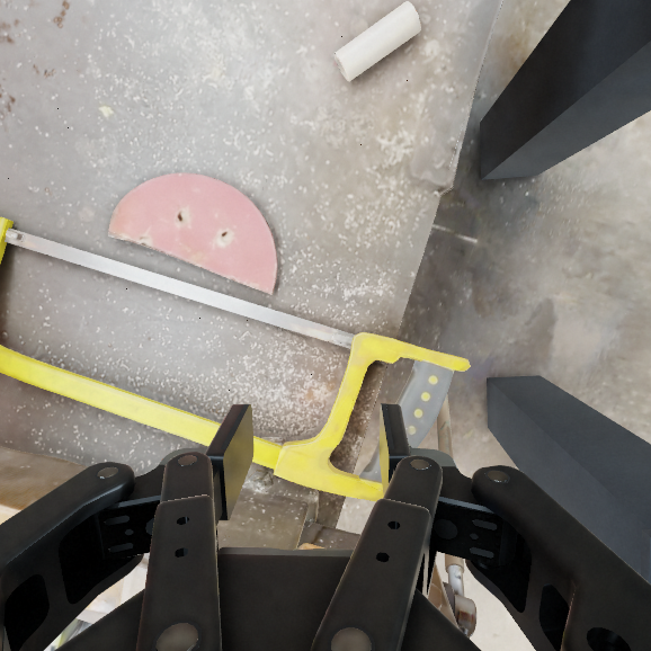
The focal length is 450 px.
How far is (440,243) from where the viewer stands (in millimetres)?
1109

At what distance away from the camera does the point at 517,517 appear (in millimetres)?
96

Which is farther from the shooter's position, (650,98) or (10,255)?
(650,98)

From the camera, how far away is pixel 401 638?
69 millimetres

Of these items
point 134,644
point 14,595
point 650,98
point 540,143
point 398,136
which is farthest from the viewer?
point 540,143

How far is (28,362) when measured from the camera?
15.14 inches

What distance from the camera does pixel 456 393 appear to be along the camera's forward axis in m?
1.15

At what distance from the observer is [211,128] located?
377 millimetres

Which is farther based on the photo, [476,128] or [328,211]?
[476,128]

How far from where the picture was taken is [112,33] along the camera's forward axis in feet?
1.23

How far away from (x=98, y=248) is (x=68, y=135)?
0.314 feet

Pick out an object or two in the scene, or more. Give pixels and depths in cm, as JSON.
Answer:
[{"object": "yellow hacksaw", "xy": [430, 385], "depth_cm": 35.8}, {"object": "pink half disc", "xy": [215, 215], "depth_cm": 37.8}, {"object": "short pale tube", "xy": [388, 30], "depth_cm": 33.4}]

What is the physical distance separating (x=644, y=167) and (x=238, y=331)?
111.1cm

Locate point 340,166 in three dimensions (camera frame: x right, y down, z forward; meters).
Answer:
(0.013, -0.130, 0.370)

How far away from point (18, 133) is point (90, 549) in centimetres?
40.5

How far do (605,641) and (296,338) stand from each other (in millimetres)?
331

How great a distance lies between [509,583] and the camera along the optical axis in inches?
4.16

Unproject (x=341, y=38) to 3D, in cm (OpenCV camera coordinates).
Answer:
(1.3, -22.5, 35.9)
